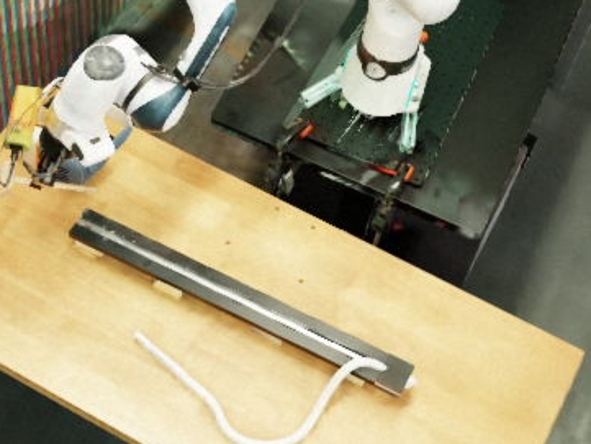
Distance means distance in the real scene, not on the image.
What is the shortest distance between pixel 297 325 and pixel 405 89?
1.852ft

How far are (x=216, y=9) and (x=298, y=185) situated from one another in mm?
1212

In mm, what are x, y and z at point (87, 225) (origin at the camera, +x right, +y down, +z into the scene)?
(-387, 6, 2299)

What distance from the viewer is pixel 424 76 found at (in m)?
2.60

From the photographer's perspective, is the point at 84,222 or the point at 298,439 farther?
the point at 84,222

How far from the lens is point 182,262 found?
226.6 centimetres

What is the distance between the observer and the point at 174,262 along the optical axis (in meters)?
2.26

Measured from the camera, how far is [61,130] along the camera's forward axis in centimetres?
205.1

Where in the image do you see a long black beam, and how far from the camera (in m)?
[90,228], 2.296 m

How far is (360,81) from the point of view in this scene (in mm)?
2488

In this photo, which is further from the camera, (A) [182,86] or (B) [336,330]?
(B) [336,330]

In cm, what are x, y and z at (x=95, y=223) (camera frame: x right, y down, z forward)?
(-37.1, 0.3, 229.2)

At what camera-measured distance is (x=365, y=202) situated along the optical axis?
111.94 inches

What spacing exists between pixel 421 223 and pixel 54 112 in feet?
2.77

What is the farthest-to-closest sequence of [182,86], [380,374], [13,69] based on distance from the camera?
[13,69], [380,374], [182,86]

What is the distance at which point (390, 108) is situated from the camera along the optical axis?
2.52 meters

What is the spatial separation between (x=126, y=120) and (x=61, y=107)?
394 millimetres

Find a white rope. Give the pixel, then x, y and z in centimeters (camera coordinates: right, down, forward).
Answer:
(146, 343), at (-26.5, 21.5, 220.0)

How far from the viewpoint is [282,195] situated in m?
3.15
